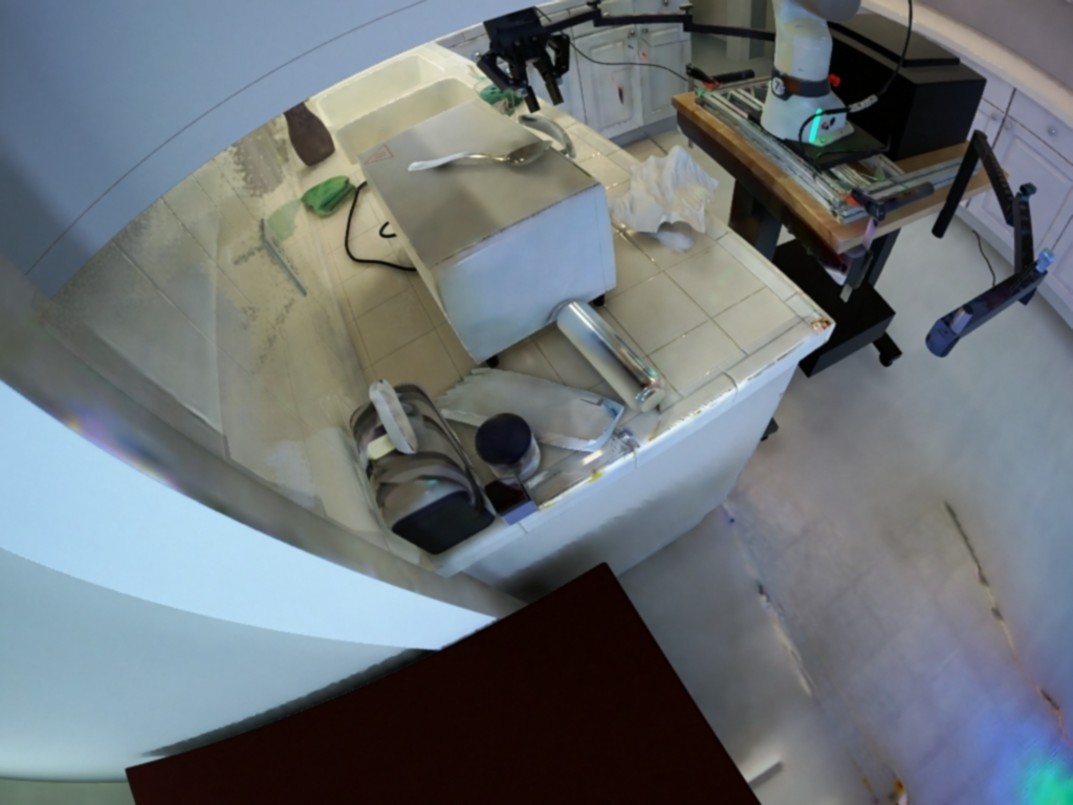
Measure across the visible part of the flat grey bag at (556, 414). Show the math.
True size ≈ 20.8 cm
Endpoints: (456, 388), (613, 429)
Size in the image = √((613 - 456)² + (429 - 388)²) = 162 px
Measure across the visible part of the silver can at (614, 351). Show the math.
True size ≈ 5.0 cm
Endpoints: (596, 369), (625, 341)
Size in the image = √((625 - 596)² + (369 - 341)²) = 40 px
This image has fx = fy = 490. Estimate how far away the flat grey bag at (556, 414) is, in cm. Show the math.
Depth = focal length × true size / size in the image = 490 × 20.8 / 162 = 62.9 cm
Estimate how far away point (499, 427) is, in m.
0.537
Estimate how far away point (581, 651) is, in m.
0.660
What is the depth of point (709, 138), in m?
0.992
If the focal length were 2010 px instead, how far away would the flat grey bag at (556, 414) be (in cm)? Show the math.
Depth = focal length × true size / size in the image = 2010 × 20.8 / 162 = 258.1 cm
